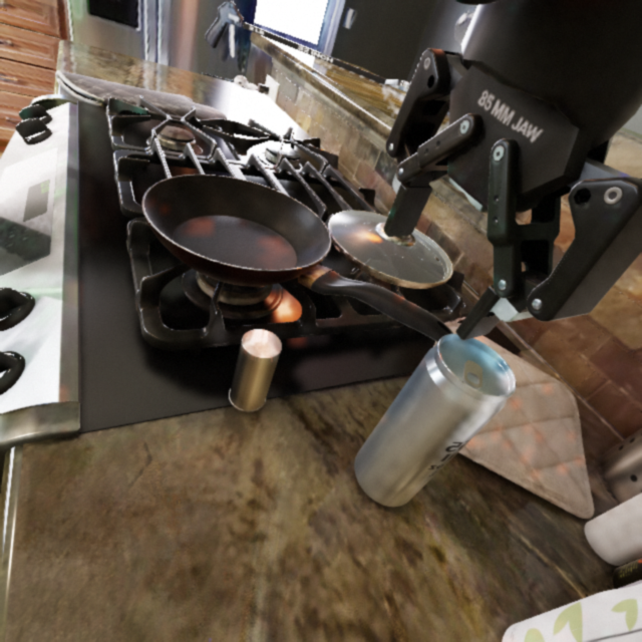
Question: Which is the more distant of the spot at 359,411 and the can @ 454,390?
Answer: the spot at 359,411

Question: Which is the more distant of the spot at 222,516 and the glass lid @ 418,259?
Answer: the glass lid @ 418,259

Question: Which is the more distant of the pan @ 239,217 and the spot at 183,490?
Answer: the pan @ 239,217

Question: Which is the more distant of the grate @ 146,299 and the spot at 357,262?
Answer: the spot at 357,262

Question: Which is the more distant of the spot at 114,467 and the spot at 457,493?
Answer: the spot at 457,493

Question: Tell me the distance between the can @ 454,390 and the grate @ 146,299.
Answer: 0.290 m

